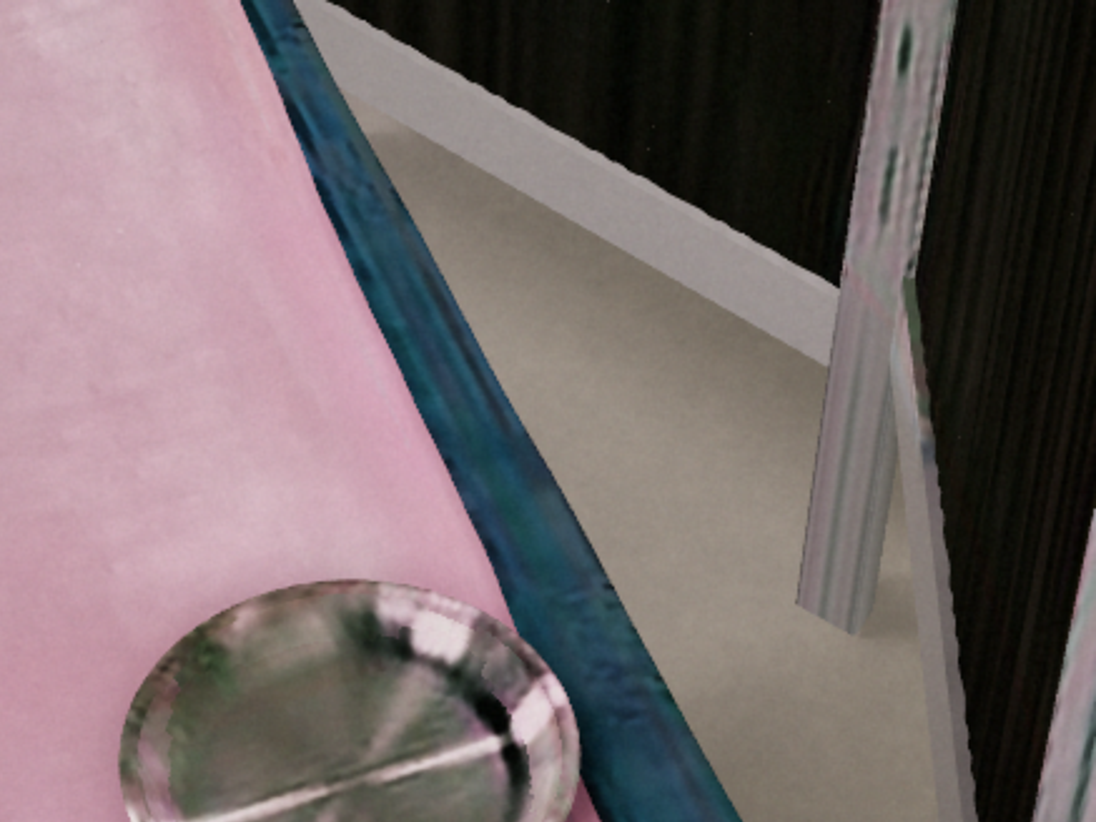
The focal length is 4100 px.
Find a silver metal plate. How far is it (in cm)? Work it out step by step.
Location: (425, 765)
Edge pixels: (117, 759), (578, 759)
Apparent size = 578 - 117 = 461 px
Real size ≈ 14.0 cm
Distance from the camera = focal length × real size / apparent size = 4100 × 14.0 / 461 = 124.5 cm
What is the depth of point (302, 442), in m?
1.35
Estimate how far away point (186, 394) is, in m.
1.37
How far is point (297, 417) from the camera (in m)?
1.36
